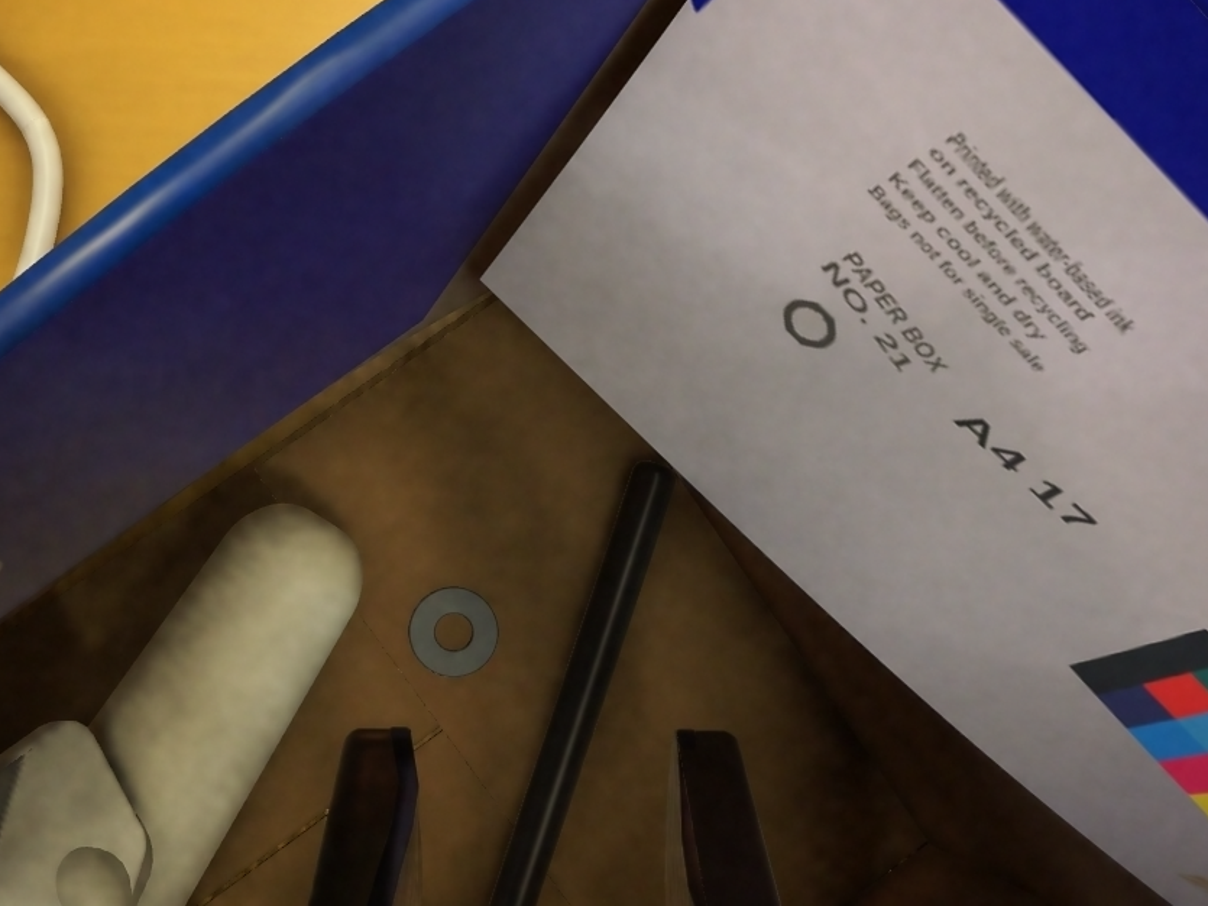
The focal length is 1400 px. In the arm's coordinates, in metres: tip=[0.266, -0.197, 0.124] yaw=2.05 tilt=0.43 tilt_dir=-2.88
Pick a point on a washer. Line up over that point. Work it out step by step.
Washer: pixel (479, 646)
Where the gripper would land: (464, 620)
Gap right in the picture ≈ 0.003 m
Gap up in the picture ≈ -0.006 m
Picture right, in the arm's axes = (cos(yaw), sin(yaw)) = (cos(2.05), sin(2.05)) = (-0.461, 0.887)
Picture up, in the arm's axes = (-sin(yaw), cos(yaw)) = (-0.887, -0.461)
Move = gap right × picture right + gap up × picture up = 0.003 × (-0.461, 0.887) + (-0.006) × (-0.887, -0.461) = (0.004, 0.005) m
New position = tip + move = (0.266, -0.197) + (0.004, 0.005) = (0.270, -0.192) m
Length of the move = √(0.004² + 0.005²) = 0.006 m
Lined up already (within 0.02 m)? 0.006 < 0.02, so yes
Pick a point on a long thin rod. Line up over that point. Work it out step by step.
Long thin rod: pixel (614, 614)
Where the gripper would land: (464, 620)
Gap right in the picture ≈ 0.031 m
Gap up in the picture ≈ 0.002 m
Picture right, in the arm's axes = (cos(yaw), sin(yaw)) = (cos(2.05), sin(2.05)) = (-0.461, 0.887)
Picture up, in the arm's axes = (-sin(yaw), cos(yaw)) = (-0.887, -0.461)
Move = gap right × picture right + gap up × picture up = 0.031 × (-0.461, 0.887) + 0.002 × (-0.887, -0.461) = (-0.016, 0.027) m
New position = tip + move = (0.266, -0.197) + (-0.016, 0.027) = (0.250, -0.170) m
Length of the move = √((-0.016)² + 0.027²) = 0.031 m
Lined up already (within 0.02 m)? 0.031 ≥ 0.02, so no
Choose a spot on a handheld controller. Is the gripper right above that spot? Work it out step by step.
Handheld controller: pixel (136, 844)
Where the gripper would land: (464, 620)
Gap right in the picture ≈ -0.062 m
Gap up in the picture ≈ -0.035 m
Picture right, in the arm's axes = (cos(yaw), sin(yaw)) = (cos(2.05), sin(2.05)) = (-0.461, 0.887)
Picture up, in the arm's axes = (-sin(yaw), cos(yaw)) = (-0.887, -0.461)
Move = gap right × picture right + gap up × picture up = -0.062 × (-0.461, 0.887) + (-0.035) × (-0.887, -0.461) = (0.060, -0.039) m
New position = tip + move = (0.266, -0.197) + (0.060, -0.039) = (0.326, -0.236) m
Length of the move = √(0.060² + (-0.039)²) = 0.072 m
Lined up (within 0.02 m)? 0.072 ≥ 0.02, so no
